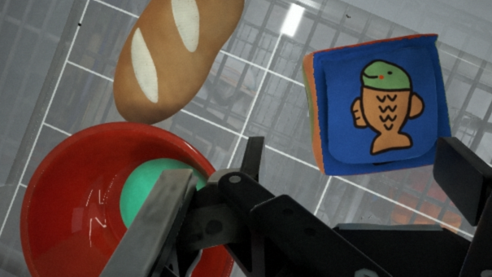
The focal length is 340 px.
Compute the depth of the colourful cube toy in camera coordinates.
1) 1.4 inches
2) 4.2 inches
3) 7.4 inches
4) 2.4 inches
3

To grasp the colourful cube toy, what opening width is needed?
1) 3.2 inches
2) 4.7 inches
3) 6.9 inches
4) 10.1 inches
1

